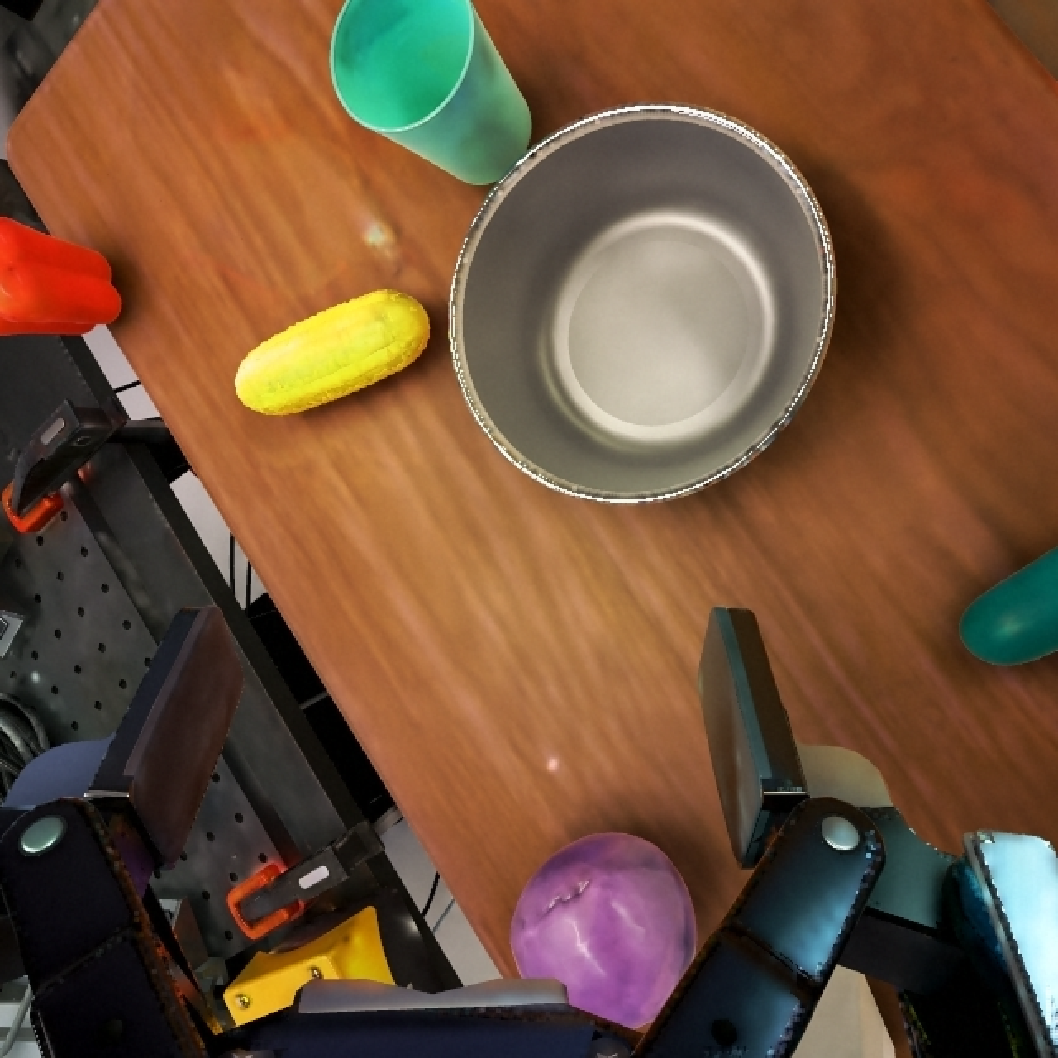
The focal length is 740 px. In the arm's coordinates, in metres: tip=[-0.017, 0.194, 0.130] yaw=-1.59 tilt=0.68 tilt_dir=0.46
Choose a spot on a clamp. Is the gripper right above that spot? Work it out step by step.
Clamp: at (38, 475)
Going straight down, the gripper lands at: (632, 529)
Offset right in the picture ≈ -0.332 m
Offset up in the picture ≈ 0.019 m
Picture right, in the arm's axes = (cos(yaw), sin(yaw)) = (cos(-1.59), sin(-1.59)) = (-0.019, -1.000)
Picture up, in the arm's axes = (-sin(yaw), cos(yaw)) = (1.000, -0.019)
Move = offset right * picture right + offset up * picture up = -0.332 * (-0.019, -1.000) + 0.019 * (1.000, -0.019) = (0.025, 0.332) m
Goal = tip + move = (-0.017, 0.194) + (0.025, 0.332) = (0.008, 0.526) m
Length of the move = sqrt(0.025^2 + 0.332^2) = 0.333 m
Lined up (within 0.02 m)? 0.333 >= 0.02, so no
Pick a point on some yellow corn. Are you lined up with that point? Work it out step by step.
Yellow corn: at (339, 356)
Going straight down, the gripper lands at: (632, 529)
Offset right in the picture ≈ -0.107 m
Offset up in the picture ≈ 0.066 m
Picture right, in the arm's axes = (cos(yaw), sin(yaw)) = (cos(-1.59), sin(-1.59)) = (-0.019, -1.000)
Picture up, in the arm's axes = (-sin(yaw), cos(yaw)) = (1.000, -0.019)
Move = offset right * picture right + offset up * picture up = -0.107 * (-0.019, -1.000) + 0.066 * (1.000, -0.019) = (0.068, 0.106) m
Goal = tip + move = (-0.017, 0.194) + (0.068, 0.106) = (0.051, 0.300) m
Length of the move = sqrt(0.068^2 + 0.106^2) = 0.126 m
Lined up (within 0.02 m)? 0.126 >= 0.02, so no
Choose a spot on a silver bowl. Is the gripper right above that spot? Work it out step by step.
Silver bowl: at (685, 248)
Going straight down, the gripper lands at: (632, 529)
Offset right in the picture ≈ 0.018 m
Offset up in the picture ≈ 0.101 m
Picture right, in the arm's axes = (cos(yaw), sin(yaw)) = (cos(-1.59), sin(-1.59)) = (-0.019, -1.000)
Picture up, in the arm's axes = (-sin(yaw), cos(yaw)) = (1.000, -0.019)
Move = offset right * picture right + offset up * picture up = 0.018 * (-0.019, -1.000) + 0.101 * (1.000, -0.019) = (0.101, -0.020) m
Goal = tip + move = (-0.017, 0.194) + (0.101, -0.020) = (0.084, 0.174) m
Length of the move = sqrt(0.101^2 + (-0.020)^2) = 0.103 m
Lined up (within 0.02 m)? 0.103 >= 0.02, so no
